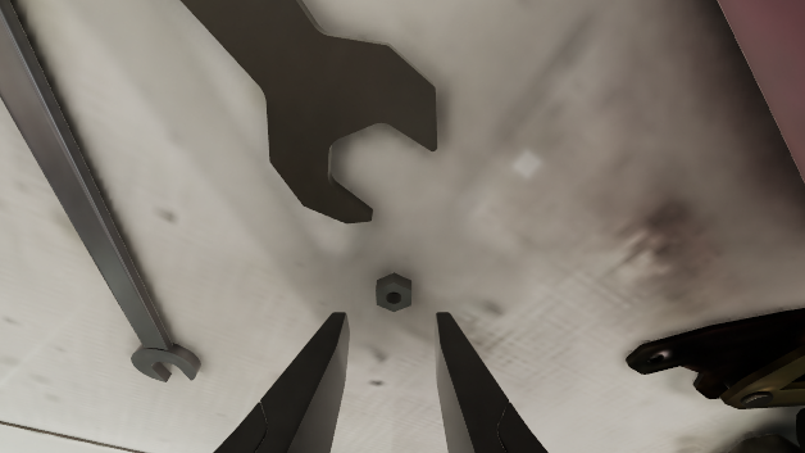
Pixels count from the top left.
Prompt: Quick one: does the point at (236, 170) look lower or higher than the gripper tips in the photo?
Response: higher

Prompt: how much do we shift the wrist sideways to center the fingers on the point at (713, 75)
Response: 7.2 cm right

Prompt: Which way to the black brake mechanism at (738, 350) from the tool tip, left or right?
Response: right

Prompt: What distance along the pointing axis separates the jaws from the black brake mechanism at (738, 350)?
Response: about 1.2 cm

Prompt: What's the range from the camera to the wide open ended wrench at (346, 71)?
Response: about 6.8 cm

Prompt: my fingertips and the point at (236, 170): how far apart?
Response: about 6.0 cm

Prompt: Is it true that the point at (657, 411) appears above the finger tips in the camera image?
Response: no

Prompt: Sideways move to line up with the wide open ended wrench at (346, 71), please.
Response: 0.8 cm left

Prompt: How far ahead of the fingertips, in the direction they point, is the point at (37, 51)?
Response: about 1.5 cm

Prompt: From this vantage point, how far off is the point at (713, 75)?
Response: about 7.2 cm

